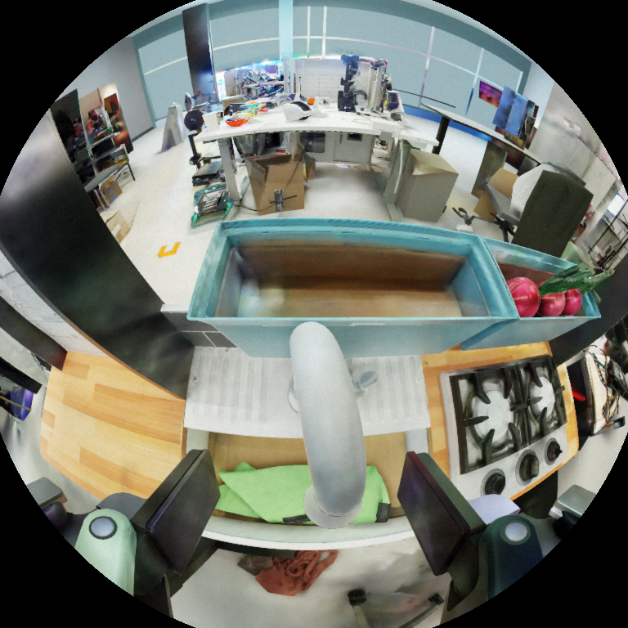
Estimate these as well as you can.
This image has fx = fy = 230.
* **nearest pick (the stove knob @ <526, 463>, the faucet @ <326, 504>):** the faucet
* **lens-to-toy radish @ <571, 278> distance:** 131 mm
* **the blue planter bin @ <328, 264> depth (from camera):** 218 mm
